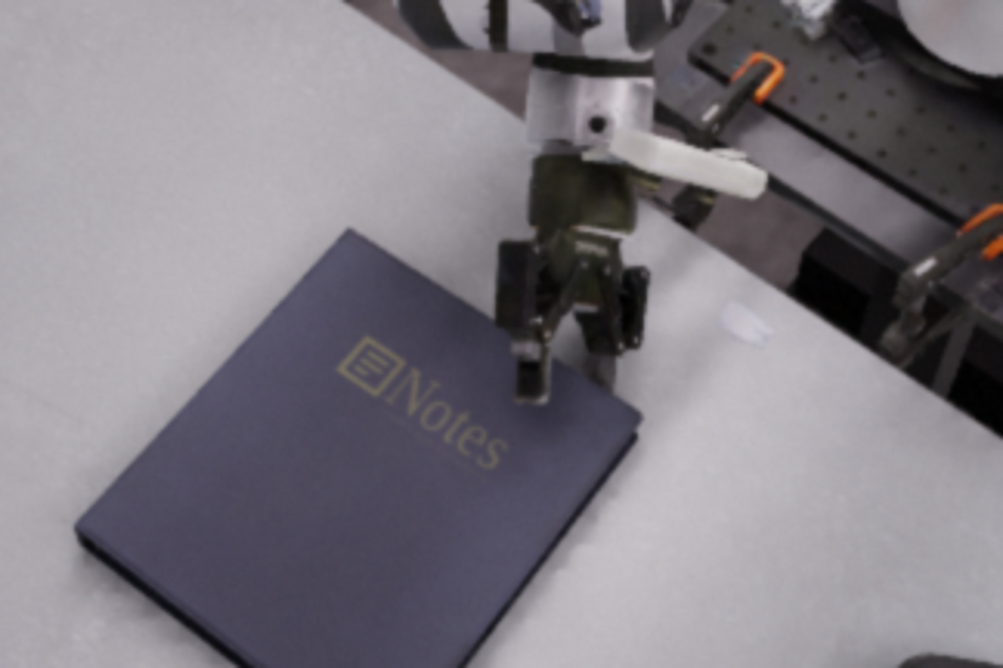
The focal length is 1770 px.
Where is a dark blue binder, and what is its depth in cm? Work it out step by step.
Location: (360, 406)
Opposite edges: (225, 655), (484, 312)
Size in pixels = √((484 - 225)² + (655 - 312)²) = 430 px
Actual size ≈ 29.6 cm
Depth = focal length · actual size / size in pixels = 1770 · 29.6 / 430 = 121.8 cm
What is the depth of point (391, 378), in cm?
122.9
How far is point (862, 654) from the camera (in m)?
1.131
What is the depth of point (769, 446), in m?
1.220
